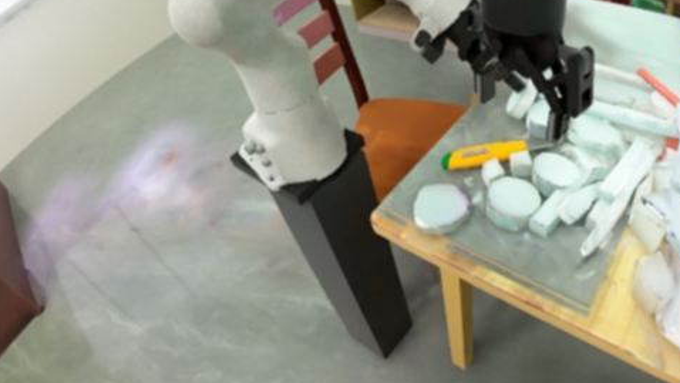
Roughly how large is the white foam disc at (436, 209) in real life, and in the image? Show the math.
Actual span: about 8.1 cm
Edge pixels: (413, 209), (469, 209)
Span in the image = 469 - 413 = 56 px
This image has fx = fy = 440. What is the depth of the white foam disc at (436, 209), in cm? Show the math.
Depth = focal length * actual span / span in the image = 440 * 8.1 / 56 = 63.6 cm
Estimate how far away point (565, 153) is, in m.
0.704
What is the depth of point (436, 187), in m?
0.665
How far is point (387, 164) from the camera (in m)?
1.203
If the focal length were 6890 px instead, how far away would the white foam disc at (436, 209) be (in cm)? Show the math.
Depth = focal length * actual span / span in the image = 6890 * 8.1 / 56 = 996.6 cm
